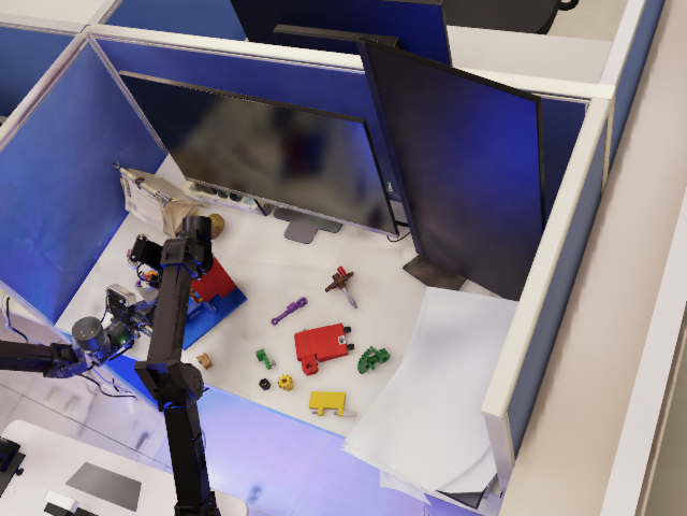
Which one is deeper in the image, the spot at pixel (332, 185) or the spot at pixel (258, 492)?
The spot at pixel (258, 492)
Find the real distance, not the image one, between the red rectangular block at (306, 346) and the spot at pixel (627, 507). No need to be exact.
Roughly 0.8 m
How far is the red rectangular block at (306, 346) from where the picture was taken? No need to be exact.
Roughly 1.6 m
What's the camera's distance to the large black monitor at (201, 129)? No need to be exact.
Roughly 1.6 m
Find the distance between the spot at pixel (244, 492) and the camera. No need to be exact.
Roughly 2.2 m
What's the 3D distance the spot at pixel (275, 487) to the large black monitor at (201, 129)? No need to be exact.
Roughly 1.2 m
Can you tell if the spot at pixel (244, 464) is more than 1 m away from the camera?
Yes
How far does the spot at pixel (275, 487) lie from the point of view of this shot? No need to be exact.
Roughly 2.2 m
